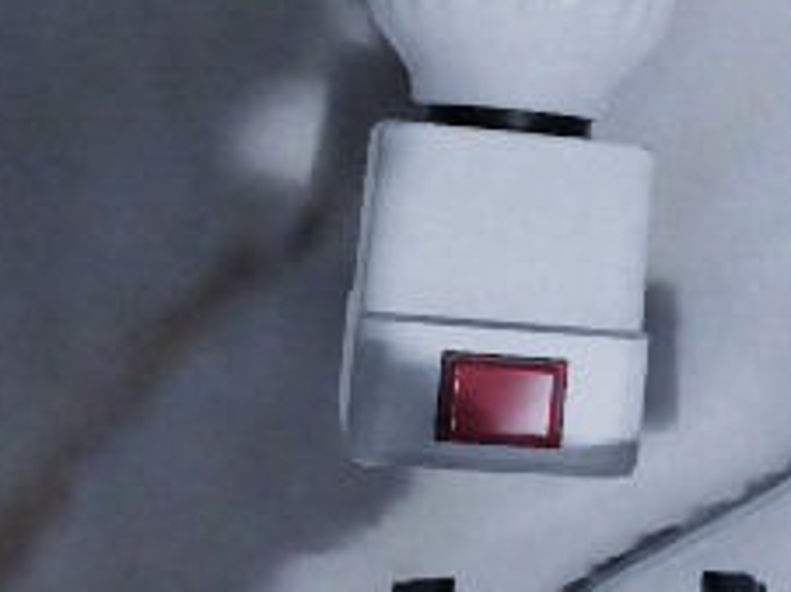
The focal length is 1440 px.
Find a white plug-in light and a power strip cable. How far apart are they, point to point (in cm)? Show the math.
White plug-in light: pixel (526, 324), depth ≈ 19.9 cm
Power strip cable: pixel (705, 537), depth ≈ 27.9 cm
Difference across the image ≈ 6.2 cm
Depth difference = 27.9 - 19.9 = 8.0 cm
Total distance = √(difference across the image² + depth difference²) = √(6.2² + 8.0²) = 10.1 cm
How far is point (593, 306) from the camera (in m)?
0.201
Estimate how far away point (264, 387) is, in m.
0.276
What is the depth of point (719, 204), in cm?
26.6
